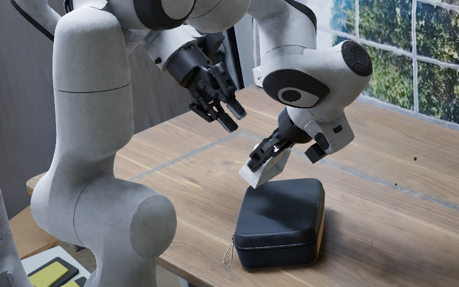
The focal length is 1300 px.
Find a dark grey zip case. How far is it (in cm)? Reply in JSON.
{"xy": [288, 231], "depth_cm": 234.9}
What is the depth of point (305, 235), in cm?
234.2
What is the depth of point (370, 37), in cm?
297.9
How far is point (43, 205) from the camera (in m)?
1.906
